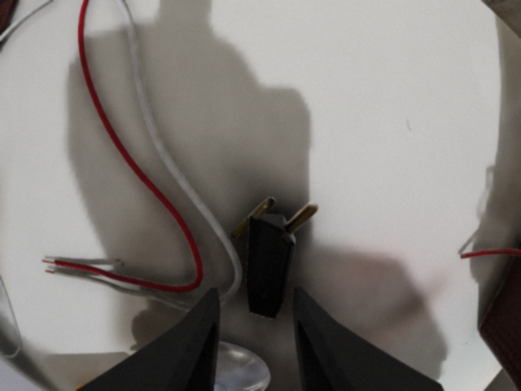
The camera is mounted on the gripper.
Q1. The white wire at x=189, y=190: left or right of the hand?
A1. Left.

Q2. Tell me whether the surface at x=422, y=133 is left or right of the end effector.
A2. Right.

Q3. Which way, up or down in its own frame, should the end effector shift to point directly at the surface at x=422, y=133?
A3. Up.

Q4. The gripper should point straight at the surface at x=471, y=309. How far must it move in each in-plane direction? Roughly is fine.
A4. Right: 17 cm and down: 5 cm.

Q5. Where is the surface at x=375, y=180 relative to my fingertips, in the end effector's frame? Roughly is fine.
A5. Right: 6 cm, up: 5 cm and forward: 3 cm.

